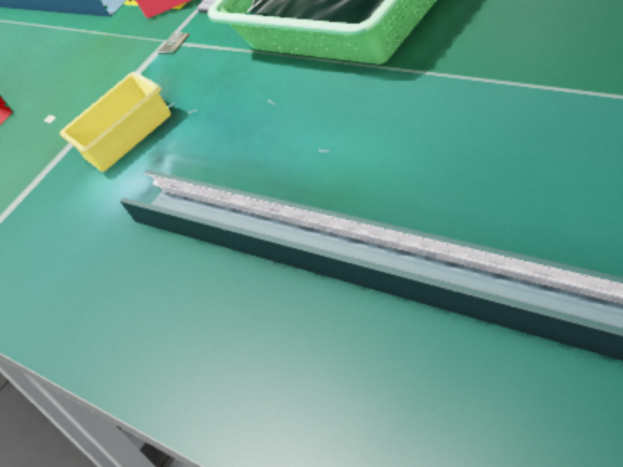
| camera depth of the grey metal rail at (284,226) (meters) | 1.28 |
| the green plastic basket at (365,34) camera range (meters) | 1.38 |
| Euclidean the grey metal rail at (284,226)–the yellow container at (105,134) (meters) | 0.38 |
| the yellow container at (105,134) observed depth (meters) | 1.51 |
| point (147,100)/point (30,426) farther from lens | point (30,426) |
| measured depth of point (235,191) (meters) | 1.30 |
| point (34,451) depth value (meters) | 2.31 |
| distance camera to point (432,300) (meters) | 1.08 |
